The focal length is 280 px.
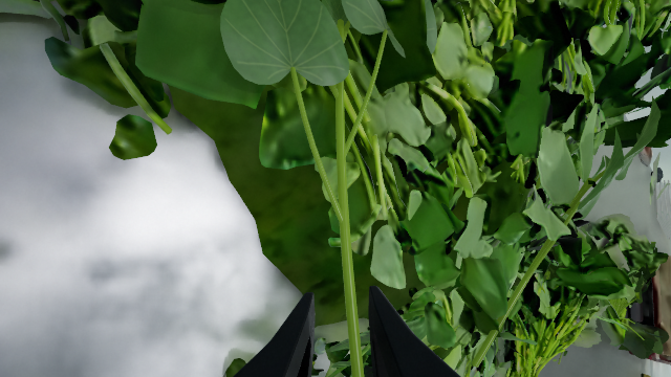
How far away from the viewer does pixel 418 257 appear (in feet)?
0.660

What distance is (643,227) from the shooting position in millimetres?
1196

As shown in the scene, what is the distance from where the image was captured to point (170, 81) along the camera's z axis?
120mm

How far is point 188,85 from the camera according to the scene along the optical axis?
0.399 feet

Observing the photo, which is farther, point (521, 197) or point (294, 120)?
point (521, 197)

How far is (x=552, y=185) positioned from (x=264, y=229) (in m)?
0.250

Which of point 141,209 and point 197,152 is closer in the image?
point 141,209

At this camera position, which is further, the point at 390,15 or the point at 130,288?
the point at 130,288

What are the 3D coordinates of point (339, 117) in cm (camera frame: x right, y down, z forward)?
(0.2, -3.6, 14.2)

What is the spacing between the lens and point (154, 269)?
0.211 m

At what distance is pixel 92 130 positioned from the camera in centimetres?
19.8

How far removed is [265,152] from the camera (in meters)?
0.155

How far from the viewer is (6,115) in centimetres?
17.5

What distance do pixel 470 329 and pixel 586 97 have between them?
0.239 meters

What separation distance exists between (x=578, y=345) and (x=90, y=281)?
2.451ft

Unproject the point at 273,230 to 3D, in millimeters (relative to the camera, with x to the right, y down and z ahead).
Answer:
(-56, 38, 252)

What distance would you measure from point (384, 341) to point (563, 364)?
0.805m
